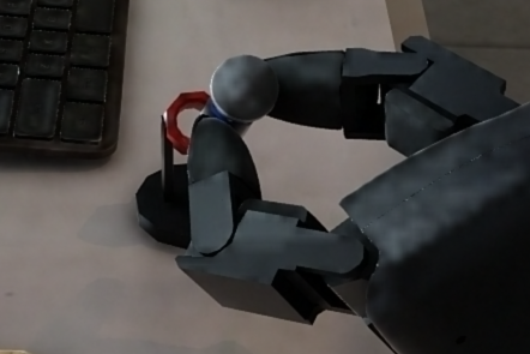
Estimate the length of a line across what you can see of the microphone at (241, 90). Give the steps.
Real size: about 2.4 cm
Edge pixels: (224, 122), (261, 58)
Size in pixels = sqrt((261 - 224)^2 + (122 - 58)^2) = 74 px
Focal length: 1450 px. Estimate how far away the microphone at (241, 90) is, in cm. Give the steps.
Depth = focal length * real size / size in pixels = 1450 * 2.4 / 74 = 47.0 cm
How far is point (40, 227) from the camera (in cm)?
56.0
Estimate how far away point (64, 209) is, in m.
0.57
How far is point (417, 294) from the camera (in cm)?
38.1
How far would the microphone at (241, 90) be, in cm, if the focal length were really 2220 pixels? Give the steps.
Depth = focal length * real size / size in pixels = 2220 * 2.4 / 74 = 72.0 cm
